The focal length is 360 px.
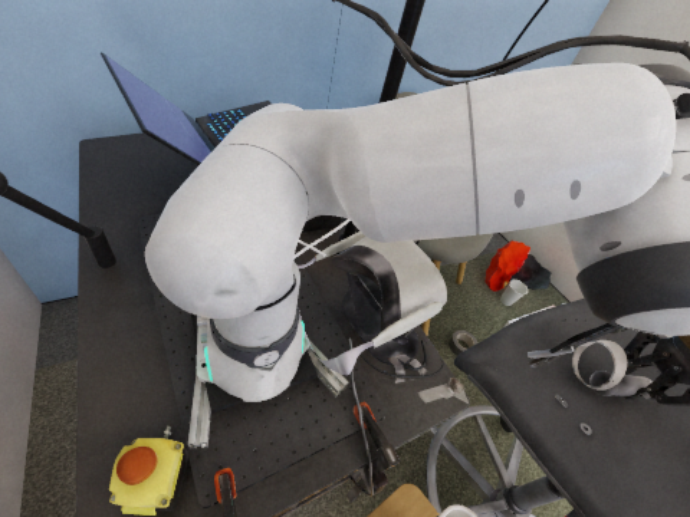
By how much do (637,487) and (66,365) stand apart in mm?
1612

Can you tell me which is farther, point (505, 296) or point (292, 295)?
point (505, 296)

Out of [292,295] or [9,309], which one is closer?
[292,295]

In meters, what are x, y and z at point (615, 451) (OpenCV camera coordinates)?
(0.449, 0.323, 0.637)

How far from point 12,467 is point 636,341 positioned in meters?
1.577

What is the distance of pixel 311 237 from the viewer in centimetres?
85.2

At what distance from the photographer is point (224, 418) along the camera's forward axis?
21.07 inches

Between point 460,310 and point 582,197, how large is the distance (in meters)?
1.632

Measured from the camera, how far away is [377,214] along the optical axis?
0.257 m

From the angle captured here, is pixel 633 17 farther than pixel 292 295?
Yes

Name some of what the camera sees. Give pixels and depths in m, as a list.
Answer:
- clamp [223, 496]: 0.451 m
- red-orange cloth [519, 253]: 1.842 m
- yellow emergency stop button [144, 478]: 0.397 m

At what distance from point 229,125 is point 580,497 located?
1013 mm

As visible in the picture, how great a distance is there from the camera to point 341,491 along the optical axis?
3.794ft

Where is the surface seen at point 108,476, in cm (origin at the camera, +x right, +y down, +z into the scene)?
(-32.9, 30.1, 46.7)

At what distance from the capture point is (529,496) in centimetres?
94.4

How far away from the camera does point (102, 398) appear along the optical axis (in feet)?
1.738

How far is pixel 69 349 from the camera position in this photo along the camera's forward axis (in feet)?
4.165

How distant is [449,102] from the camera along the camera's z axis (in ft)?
0.773
